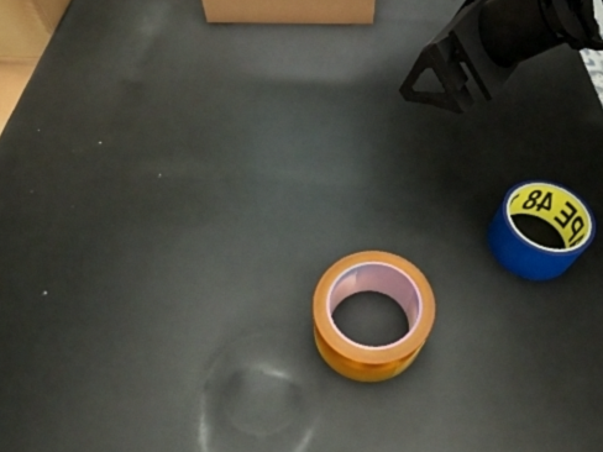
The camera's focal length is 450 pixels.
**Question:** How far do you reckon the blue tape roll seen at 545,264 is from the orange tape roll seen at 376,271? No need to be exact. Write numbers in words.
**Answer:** sixteen centimetres

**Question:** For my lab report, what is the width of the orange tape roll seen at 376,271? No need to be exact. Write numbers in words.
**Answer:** ten centimetres

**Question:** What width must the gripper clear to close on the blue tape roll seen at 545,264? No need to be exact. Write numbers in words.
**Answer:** eight centimetres

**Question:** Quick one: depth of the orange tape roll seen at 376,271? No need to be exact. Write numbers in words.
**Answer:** forty-one centimetres

